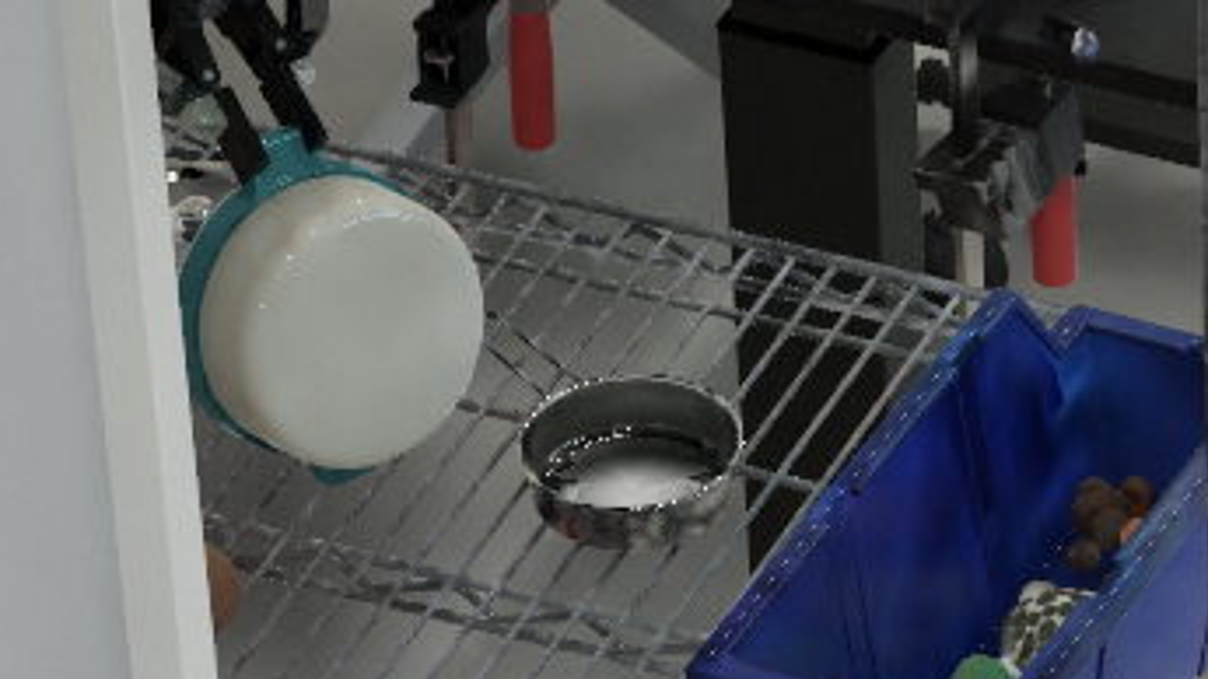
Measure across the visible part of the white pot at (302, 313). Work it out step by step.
Actual size ≈ 13.3 cm
Opposite edges: (192, 239), (462, 394)
Size in pixels = √((462 − 192)² + (394 − 239)²) = 311 px
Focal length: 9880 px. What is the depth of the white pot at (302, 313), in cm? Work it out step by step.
Depth = focal length × actual size ÷ size in pixels = 9880 × 13.3 ÷ 311 = 422.5 cm
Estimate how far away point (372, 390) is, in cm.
418.2
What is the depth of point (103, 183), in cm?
288.7
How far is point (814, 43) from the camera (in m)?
4.637
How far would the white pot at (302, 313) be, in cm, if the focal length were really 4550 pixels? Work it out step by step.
Depth = focal length × actual size ÷ size in pixels = 4550 × 13.3 ÷ 311 = 194.6 cm
